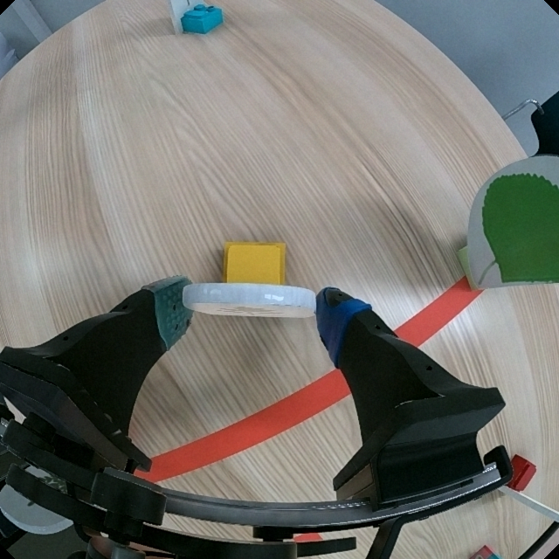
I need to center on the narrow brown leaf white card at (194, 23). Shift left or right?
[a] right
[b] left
b
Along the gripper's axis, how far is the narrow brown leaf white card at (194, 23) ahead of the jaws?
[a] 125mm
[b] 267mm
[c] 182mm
c
